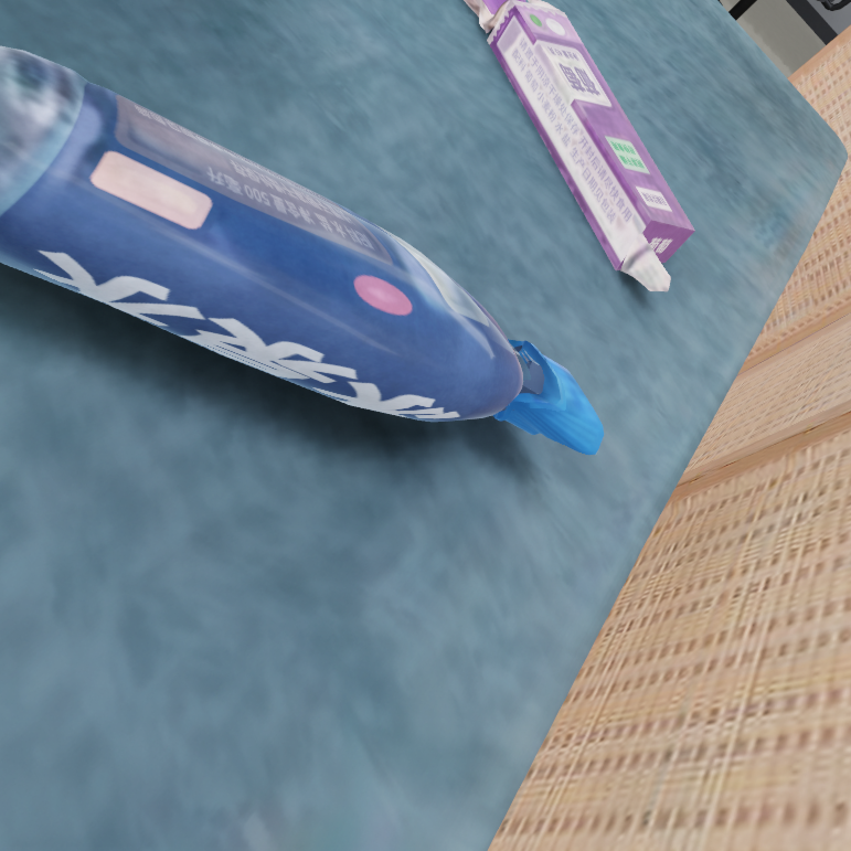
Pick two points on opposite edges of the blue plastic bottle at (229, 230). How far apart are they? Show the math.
Physical size ≈ 6.3 cm
Edges: (184, 338), (257, 163)
Size in pixels = √((257 - 184)² + (338 - 163)²) = 190 px
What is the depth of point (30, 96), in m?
0.20
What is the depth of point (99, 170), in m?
0.20
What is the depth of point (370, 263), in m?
0.24
